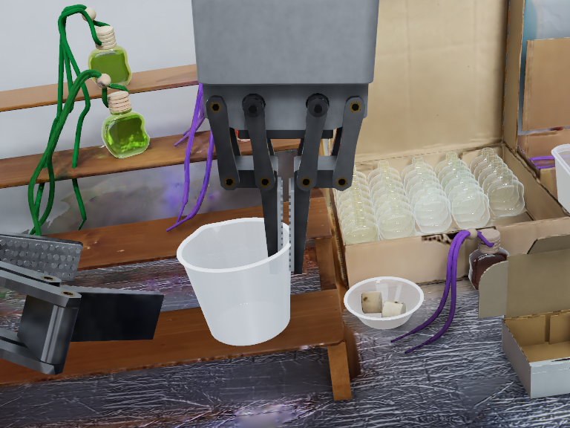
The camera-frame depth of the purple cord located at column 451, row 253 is 24in.
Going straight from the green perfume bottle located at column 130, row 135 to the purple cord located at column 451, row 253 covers 12in.
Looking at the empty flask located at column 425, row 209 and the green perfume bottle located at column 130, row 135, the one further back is the empty flask.
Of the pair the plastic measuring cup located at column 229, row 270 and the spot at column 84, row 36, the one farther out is the spot at column 84, row 36.
